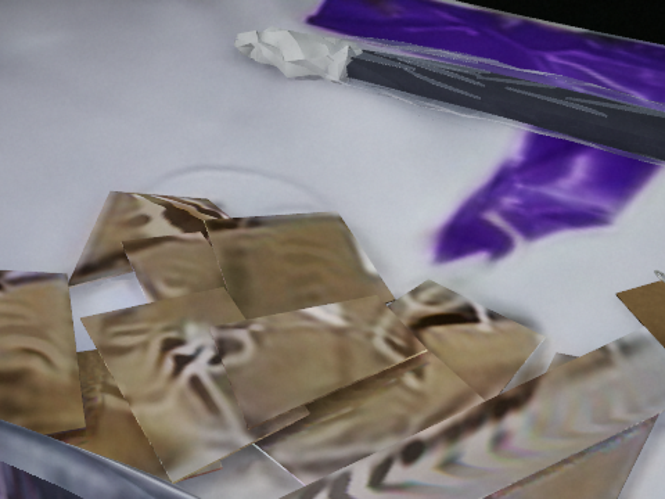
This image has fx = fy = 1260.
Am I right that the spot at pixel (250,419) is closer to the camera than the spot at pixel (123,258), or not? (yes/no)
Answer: yes
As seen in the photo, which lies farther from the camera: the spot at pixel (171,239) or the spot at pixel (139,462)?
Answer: the spot at pixel (171,239)
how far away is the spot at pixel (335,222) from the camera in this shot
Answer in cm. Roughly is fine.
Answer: 43 cm
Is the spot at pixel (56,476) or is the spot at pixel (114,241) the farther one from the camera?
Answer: the spot at pixel (114,241)
